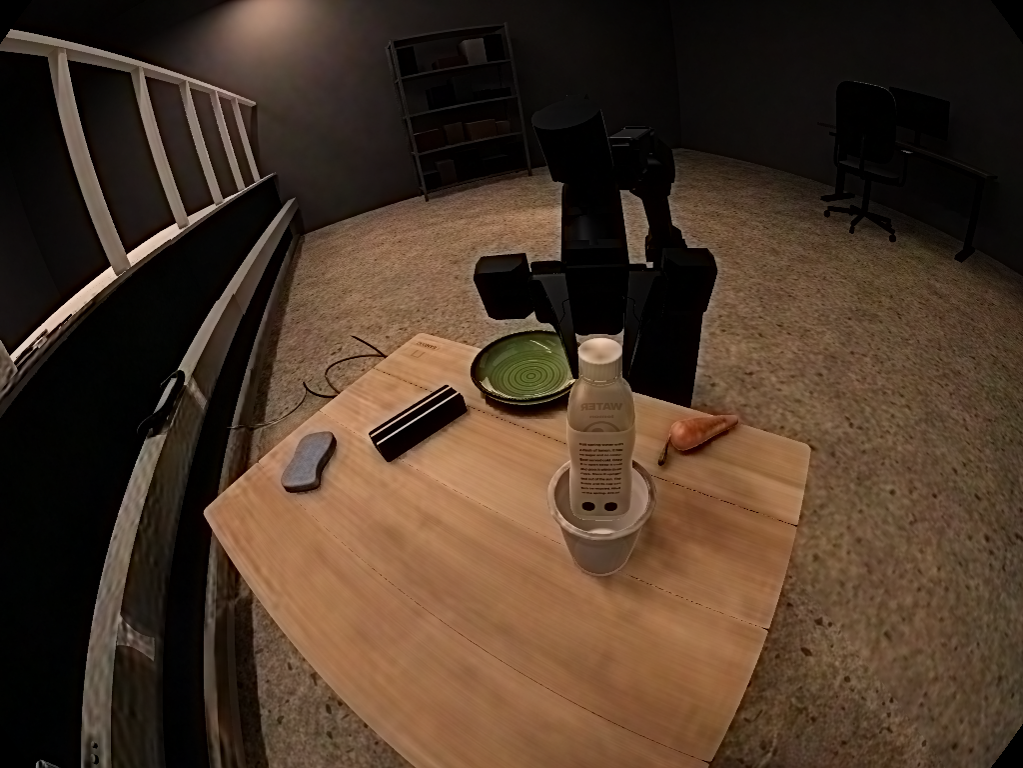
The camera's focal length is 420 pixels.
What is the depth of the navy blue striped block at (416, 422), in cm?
67.5
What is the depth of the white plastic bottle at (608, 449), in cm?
32.5
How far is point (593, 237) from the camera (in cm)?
31.2
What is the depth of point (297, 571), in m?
0.486
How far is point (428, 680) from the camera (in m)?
0.364
